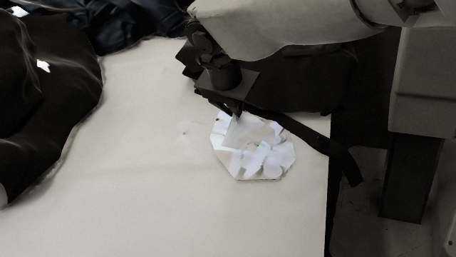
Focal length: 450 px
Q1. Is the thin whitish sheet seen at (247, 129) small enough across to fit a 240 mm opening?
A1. yes

